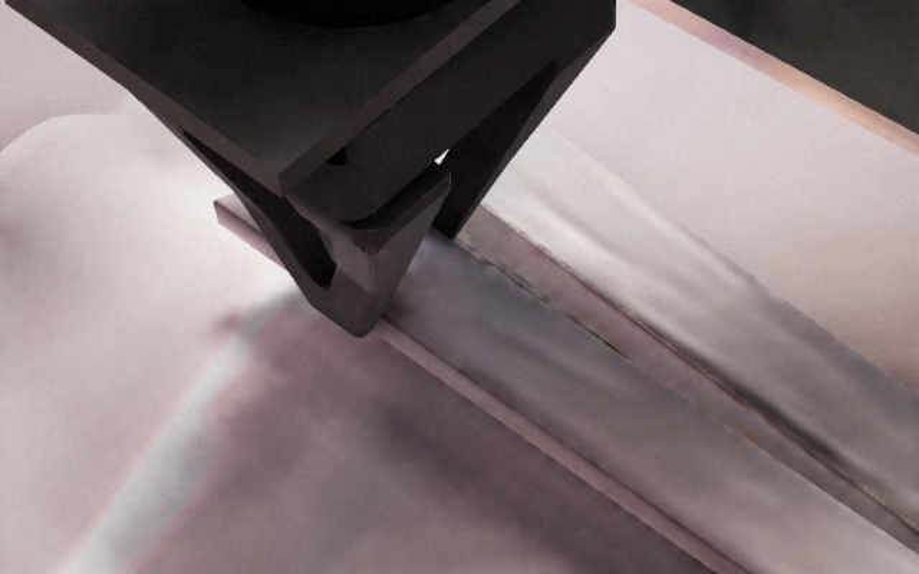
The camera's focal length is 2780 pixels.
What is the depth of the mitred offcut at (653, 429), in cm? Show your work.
Actual span ≈ 2.4 cm
Opposite edges: (609, 496), (678, 393)
Span in the image = sqrt((678 - 609)^2 + (496 - 393)^2) = 124 px
Distance from the camera = focal length * actual span / span in the image = 2780 * 2.4 / 124 = 53.8 cm
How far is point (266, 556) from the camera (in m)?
0.537
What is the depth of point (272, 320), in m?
0.573
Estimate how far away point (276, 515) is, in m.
0.543
